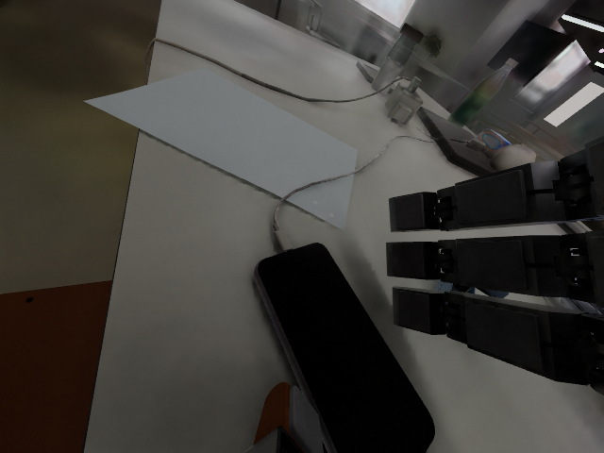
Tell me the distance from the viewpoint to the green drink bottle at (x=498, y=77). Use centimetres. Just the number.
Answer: 75.6
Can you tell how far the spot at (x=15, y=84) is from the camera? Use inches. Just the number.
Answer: 42.8
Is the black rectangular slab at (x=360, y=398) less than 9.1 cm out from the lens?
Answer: No
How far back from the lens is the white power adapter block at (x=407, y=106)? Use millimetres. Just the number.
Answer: 561
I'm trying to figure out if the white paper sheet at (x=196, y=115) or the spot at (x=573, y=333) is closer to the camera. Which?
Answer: spot at (x=573, y=333)
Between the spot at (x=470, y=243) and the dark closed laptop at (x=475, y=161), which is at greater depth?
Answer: dark closed laptop at (x=475, y=161)
